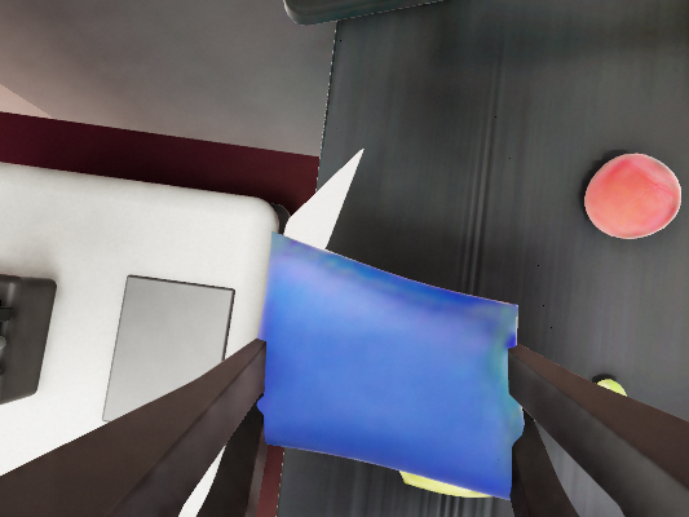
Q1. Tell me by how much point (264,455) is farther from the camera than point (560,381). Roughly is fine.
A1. 3 cm.

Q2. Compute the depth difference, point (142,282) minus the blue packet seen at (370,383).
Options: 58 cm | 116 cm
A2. 58 cm

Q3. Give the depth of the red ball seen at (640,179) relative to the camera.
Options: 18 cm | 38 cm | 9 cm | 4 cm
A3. 18 cm

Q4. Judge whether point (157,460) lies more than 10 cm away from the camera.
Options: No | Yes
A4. No

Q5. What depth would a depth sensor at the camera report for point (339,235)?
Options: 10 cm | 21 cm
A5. 21 cm

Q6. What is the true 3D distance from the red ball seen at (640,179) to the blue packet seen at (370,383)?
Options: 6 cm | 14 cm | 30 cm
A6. 14 cm

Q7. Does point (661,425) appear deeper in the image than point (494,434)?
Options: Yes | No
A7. No

